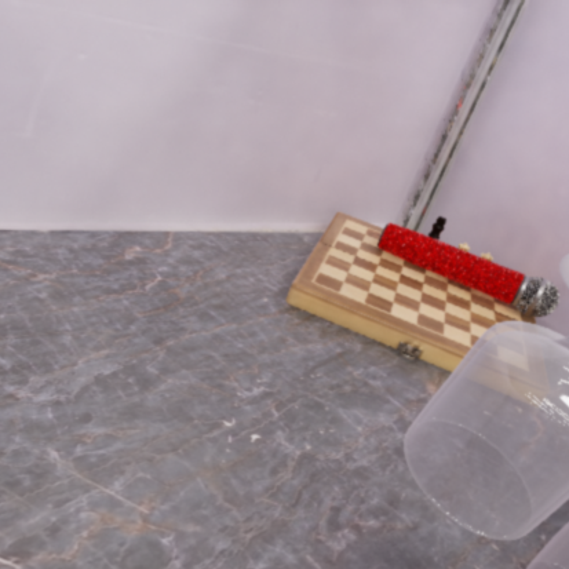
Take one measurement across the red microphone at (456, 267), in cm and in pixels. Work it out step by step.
Actual span ≈ 23.1 cm
Edges: (378, 239), (557, 304)
Span in pixels = √((557 - 378)² + (304 - 239)²) = 190 px
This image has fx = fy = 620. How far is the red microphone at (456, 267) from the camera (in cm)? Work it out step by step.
Depth = focal length · actual span / span in pixels = 620 · 23.1 / 190 = 75.4 cm
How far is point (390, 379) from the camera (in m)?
0.63
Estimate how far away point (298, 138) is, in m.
0.85
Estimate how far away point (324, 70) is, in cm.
80.4
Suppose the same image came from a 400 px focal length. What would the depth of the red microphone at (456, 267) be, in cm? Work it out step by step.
Depth = focal length · actual span / span in pixels = 400 · 23.1 / 190 = 48.6 cm
